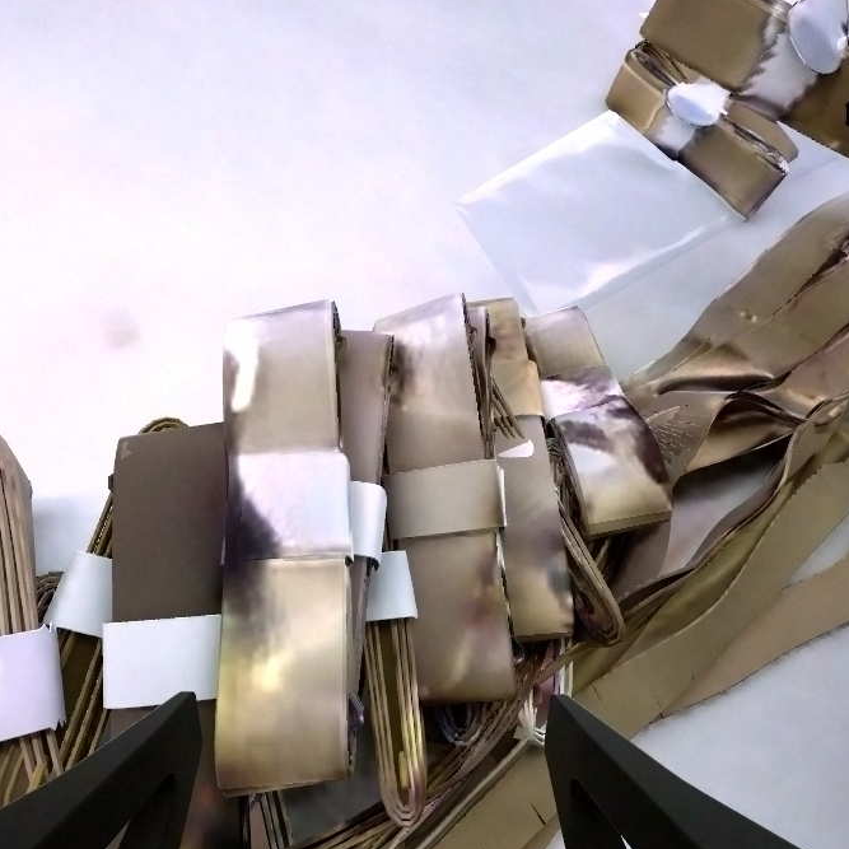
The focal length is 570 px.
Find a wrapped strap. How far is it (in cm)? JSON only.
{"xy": [280, 661], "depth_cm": 19.4}
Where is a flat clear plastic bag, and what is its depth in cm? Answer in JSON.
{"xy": [624, 192], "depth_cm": 52.7}
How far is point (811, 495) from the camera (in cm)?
42.6
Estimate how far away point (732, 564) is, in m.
0.400
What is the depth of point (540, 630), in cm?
28.2
